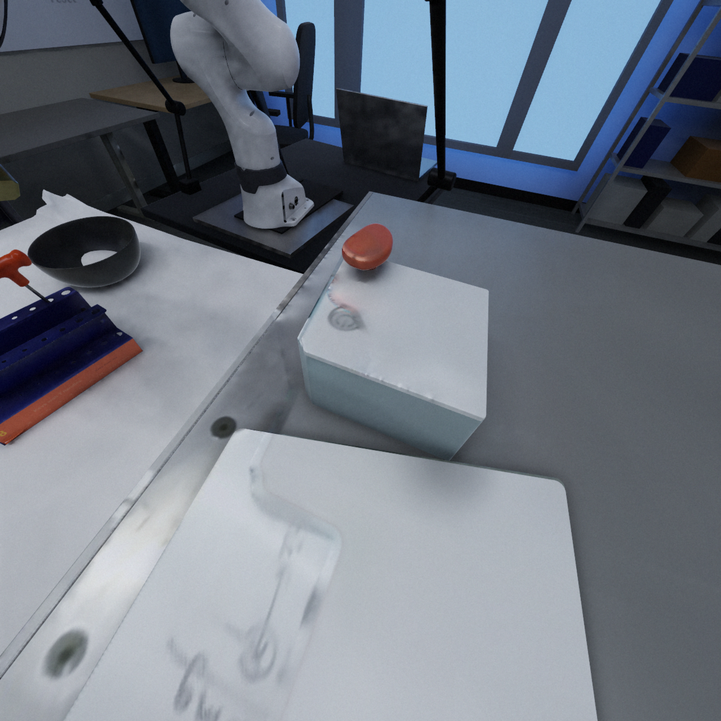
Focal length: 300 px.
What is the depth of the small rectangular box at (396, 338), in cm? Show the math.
True size ~ 11.4 cm
Edges: (317, 299), (486, 382)
Size in the image = sqrt((486 - 317)**2 + (382 - 299)**2) = 188 px
Distance from the camera = focal length * true size / size in the image = 300 * 11.4 / 188 = 18.2 cm
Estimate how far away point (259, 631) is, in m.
0.126
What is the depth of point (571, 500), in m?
0.184
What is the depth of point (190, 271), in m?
0.611
